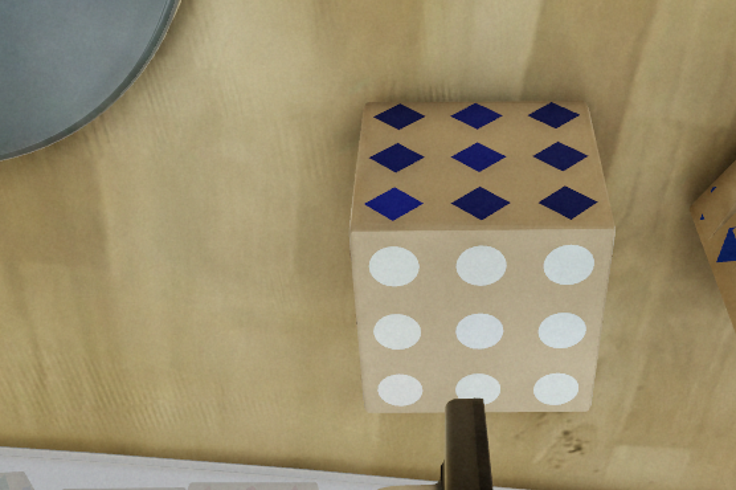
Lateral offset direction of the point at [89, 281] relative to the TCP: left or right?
Left.
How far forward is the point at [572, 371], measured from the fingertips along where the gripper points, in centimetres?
~5.9 cm.
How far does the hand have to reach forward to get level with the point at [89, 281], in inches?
~4.5 in.
